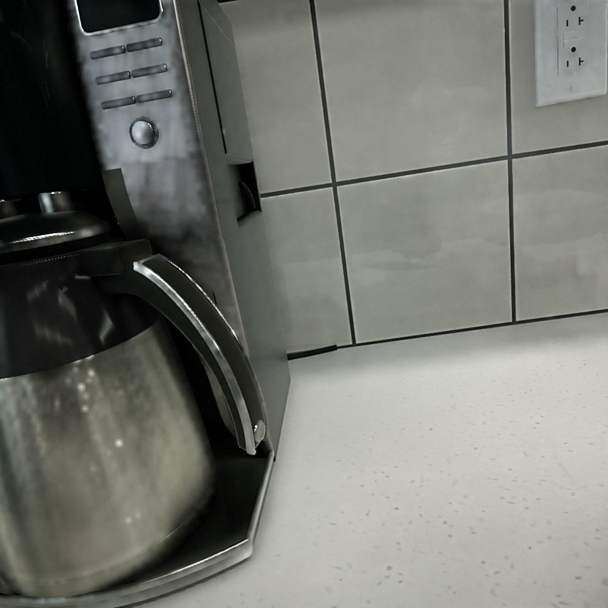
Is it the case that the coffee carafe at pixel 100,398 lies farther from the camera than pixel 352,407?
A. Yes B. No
B. No

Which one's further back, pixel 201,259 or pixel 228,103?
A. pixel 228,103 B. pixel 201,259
A. pixel 228,103

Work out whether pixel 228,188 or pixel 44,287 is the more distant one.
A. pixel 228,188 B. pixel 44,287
A. pixel 228,188

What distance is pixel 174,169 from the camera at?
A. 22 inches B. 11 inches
B. 11 inches

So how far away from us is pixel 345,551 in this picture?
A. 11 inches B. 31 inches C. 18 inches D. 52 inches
A. 11 inches

